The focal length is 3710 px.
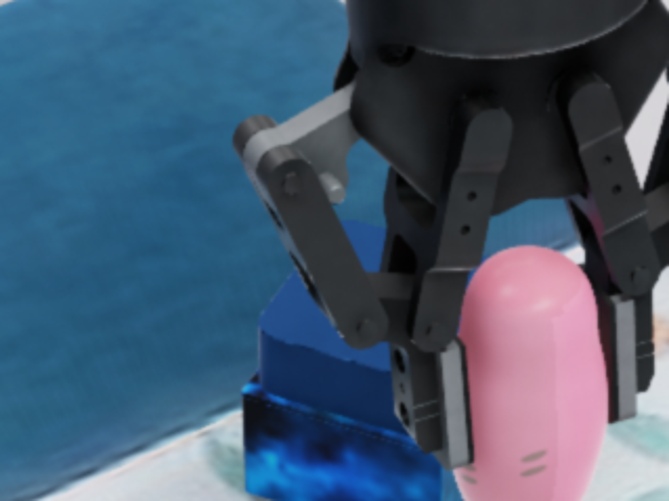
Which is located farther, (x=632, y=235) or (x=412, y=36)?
(x=632, y=235)

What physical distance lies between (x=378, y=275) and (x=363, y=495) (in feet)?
0.535

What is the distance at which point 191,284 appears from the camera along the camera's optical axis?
1157 millimetres

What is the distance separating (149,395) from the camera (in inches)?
43.96

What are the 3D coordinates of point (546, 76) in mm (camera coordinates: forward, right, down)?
(881, 50, -41)

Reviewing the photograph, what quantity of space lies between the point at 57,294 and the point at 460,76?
310 millimetres

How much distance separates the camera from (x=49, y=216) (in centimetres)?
118.4

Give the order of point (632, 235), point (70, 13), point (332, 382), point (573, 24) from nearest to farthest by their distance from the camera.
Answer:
point (573, 24), point (632, 235), point (332, 382), point (70, 13)

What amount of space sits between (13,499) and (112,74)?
8.25 inches

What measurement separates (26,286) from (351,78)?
300 millimetres

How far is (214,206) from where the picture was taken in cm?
118.7

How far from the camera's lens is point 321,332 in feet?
3.420

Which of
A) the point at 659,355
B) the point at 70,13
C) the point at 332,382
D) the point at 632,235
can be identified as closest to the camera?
the point at 632,235

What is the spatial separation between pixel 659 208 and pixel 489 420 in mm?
68

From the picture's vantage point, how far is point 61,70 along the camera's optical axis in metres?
1.245

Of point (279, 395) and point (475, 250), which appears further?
point (279, 395)

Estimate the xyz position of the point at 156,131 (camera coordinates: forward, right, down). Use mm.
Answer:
(1219, -59, -39)

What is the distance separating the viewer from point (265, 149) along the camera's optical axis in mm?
870

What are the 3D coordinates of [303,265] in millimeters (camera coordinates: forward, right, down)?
(886, -8, 4)

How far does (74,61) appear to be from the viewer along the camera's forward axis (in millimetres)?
1249

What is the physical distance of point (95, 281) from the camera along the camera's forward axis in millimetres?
1159

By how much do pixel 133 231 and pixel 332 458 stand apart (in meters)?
0.152

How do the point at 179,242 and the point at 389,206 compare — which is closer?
the point at 389,206
